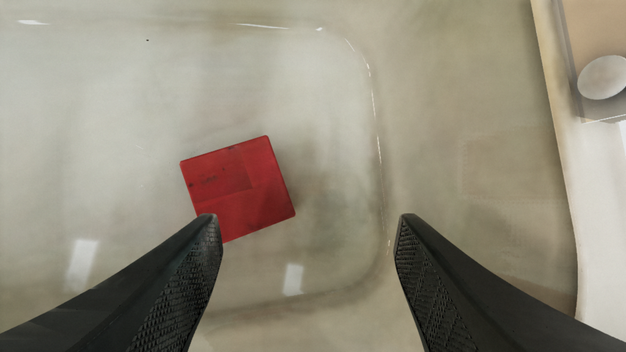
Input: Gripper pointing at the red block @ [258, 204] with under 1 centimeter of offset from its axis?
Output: no
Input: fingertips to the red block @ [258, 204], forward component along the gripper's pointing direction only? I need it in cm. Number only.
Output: 3.7
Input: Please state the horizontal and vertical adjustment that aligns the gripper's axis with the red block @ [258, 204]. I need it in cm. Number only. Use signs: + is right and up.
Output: (-2.7, -1.1)
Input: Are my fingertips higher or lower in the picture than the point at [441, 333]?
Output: higher
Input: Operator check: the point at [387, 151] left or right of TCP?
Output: right
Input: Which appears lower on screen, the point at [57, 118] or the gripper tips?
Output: the gripper tips
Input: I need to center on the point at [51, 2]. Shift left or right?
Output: left
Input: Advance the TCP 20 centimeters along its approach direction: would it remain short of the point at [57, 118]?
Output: no
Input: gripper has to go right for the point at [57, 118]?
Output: no
